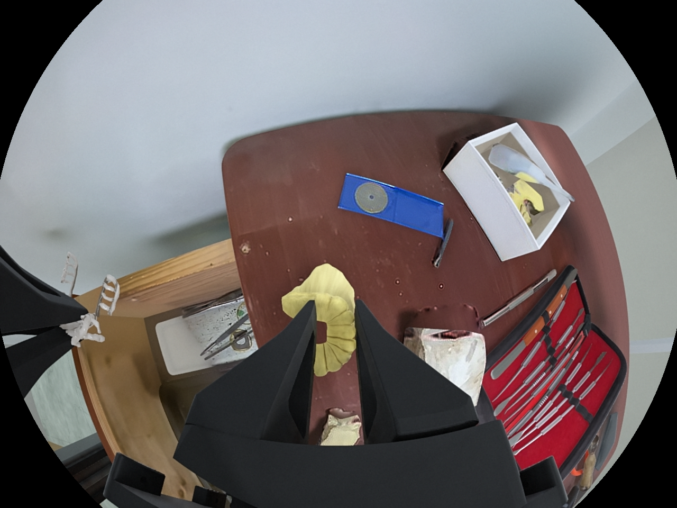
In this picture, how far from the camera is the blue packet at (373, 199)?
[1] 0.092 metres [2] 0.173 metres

[2] 0.173 metres

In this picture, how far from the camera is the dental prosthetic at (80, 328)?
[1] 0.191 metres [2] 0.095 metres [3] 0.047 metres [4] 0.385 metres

[3] 0.047 metres

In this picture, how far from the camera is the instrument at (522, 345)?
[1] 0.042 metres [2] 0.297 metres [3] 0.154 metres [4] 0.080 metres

[3] 0.154 metres

